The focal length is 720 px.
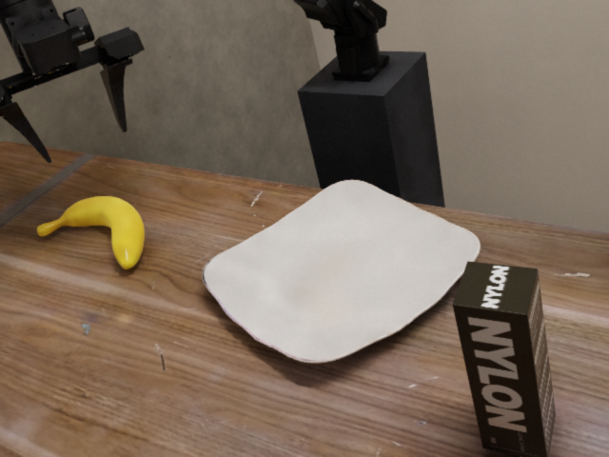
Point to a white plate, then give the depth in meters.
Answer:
(382, 278), 0.643 meters

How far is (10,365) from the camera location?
665 mm

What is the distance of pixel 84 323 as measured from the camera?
27.27 inches

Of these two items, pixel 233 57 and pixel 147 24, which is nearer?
pixel 147 24

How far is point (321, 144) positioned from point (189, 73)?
0.505m

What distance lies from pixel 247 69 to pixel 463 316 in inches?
50.40

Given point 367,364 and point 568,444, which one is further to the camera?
point 367,364

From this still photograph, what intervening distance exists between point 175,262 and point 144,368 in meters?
0.150

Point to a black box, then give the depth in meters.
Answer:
[499,325], 0.410 meters

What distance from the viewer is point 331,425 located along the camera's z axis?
1.733ft

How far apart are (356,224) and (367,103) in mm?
318

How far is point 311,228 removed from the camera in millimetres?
722

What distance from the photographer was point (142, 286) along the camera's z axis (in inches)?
28.42

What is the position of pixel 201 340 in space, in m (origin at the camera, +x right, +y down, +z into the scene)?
(-0.092, 0.099, 0.636)

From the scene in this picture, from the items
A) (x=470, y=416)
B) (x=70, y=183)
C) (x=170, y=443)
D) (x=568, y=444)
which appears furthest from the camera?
(x=70, y=183)

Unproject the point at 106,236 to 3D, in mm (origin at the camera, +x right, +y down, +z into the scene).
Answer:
(-226, 9, 815)

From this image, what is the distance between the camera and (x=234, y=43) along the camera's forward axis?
156.0 cm

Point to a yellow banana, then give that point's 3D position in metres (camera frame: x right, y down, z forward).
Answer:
(114,217), at (-0.207, -0.012, 0.782)

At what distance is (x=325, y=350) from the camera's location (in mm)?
562

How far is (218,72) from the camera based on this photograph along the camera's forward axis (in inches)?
60.30
